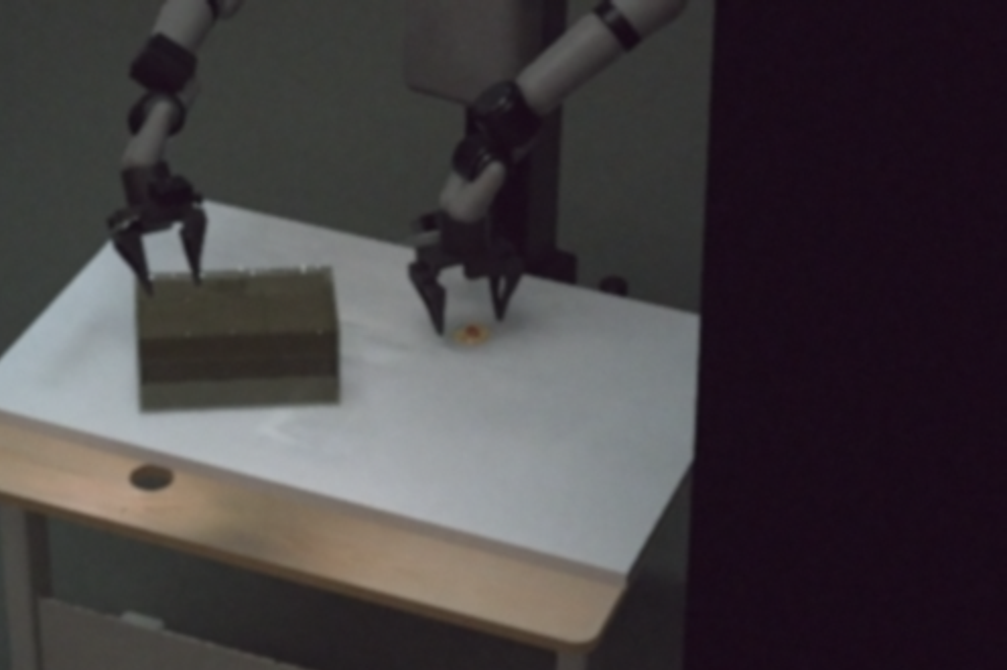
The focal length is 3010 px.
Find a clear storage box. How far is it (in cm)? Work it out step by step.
Position in the image: (189, 350)
Edge pixels: (136, 343), (341, 335)
Size in pixels = √((341 - 136)² + (343 - 335)²) = 205 px
True size ≈ 22.8 cm
Distance = focal length · true size / size in pixels = 3010 · 22.8 / 205 = 334.8 cm
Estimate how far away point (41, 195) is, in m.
4.890
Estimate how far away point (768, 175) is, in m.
1.800
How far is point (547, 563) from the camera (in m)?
3.206
